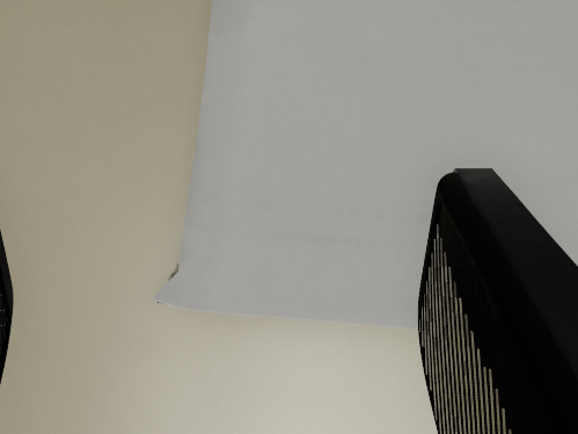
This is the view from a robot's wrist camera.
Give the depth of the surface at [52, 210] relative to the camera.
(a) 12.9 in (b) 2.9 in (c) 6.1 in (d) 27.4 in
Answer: (c) 6.1 in
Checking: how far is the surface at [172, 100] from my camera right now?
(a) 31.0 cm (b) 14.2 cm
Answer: (b) 14.2 cm
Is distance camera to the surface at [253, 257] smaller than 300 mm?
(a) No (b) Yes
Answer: (b) Yes
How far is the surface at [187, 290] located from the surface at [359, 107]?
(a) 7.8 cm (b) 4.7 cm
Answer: (b) 4.7 cm
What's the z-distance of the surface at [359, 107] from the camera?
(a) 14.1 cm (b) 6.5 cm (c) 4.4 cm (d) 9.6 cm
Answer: (a) 14.1 cm
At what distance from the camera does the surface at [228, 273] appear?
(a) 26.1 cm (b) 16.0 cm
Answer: (b) 16.0 cm
